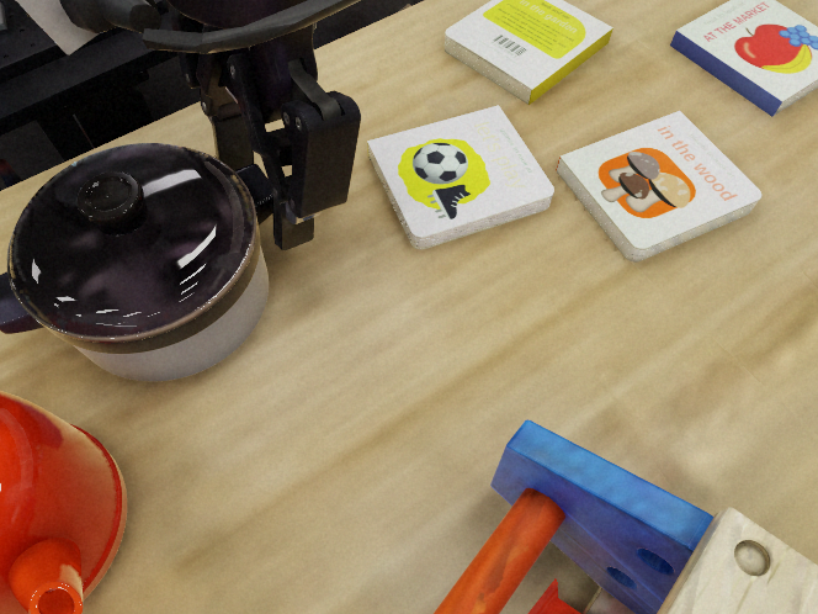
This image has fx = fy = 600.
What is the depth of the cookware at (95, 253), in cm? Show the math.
Real size ≈ 12.5 cm
Endpoints: (10, 282), (253, 201)
Size in pixels = √((253 - 10)² + (282 - 201)²) = 256 px
Depth = focal length × real size / size in pixels = 600 × 12.5 / 256 = 29.3 cm
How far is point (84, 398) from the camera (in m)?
0.337
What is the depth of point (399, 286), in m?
0.370
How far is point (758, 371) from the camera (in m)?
0.343
